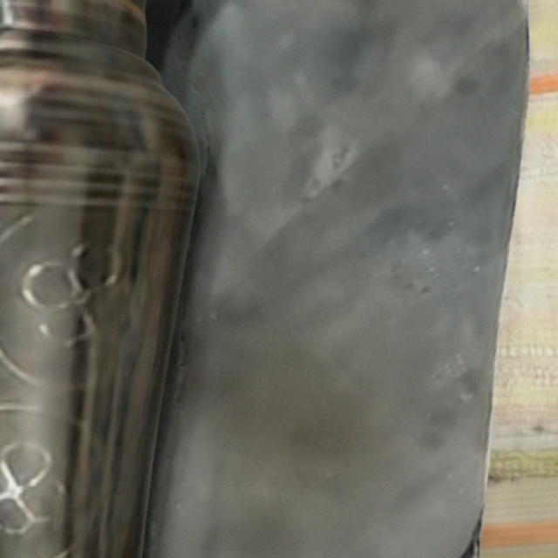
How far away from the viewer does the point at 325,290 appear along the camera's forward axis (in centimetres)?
23.5

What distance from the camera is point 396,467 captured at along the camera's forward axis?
9.78 inches

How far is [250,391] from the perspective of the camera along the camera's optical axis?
22.8cm

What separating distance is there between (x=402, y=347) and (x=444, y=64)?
0.11 m

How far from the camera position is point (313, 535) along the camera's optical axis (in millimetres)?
235

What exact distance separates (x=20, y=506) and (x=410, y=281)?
0.16 metres

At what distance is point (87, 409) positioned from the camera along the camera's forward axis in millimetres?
175

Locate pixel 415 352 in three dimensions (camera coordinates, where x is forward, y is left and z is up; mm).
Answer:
(252, -55, -30)

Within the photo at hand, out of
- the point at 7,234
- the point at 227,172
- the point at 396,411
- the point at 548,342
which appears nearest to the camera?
the point at 7,234

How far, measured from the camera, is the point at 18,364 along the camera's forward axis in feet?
0.54

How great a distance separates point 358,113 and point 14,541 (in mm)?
177

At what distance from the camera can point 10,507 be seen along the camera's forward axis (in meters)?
0.17

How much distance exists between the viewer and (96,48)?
171mm

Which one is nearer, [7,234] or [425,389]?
[7,234]

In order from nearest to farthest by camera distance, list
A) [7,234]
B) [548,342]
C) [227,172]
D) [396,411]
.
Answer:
1. [7,234]
2. [227,172]
3. [396,411]
4. [548,342]

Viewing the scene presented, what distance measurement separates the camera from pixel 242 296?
8.67 inches

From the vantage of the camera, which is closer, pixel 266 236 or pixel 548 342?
pixel 266 236

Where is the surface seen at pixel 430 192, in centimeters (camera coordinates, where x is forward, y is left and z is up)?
(24.9, -6.0, 3.4)

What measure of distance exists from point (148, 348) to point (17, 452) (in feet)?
0.15

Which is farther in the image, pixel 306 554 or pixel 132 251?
pixel 306 554

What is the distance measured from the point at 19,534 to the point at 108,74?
0.423ft

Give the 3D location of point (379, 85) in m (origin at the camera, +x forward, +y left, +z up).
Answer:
(0.232, -0.037, 0.071)

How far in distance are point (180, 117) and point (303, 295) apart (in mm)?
80
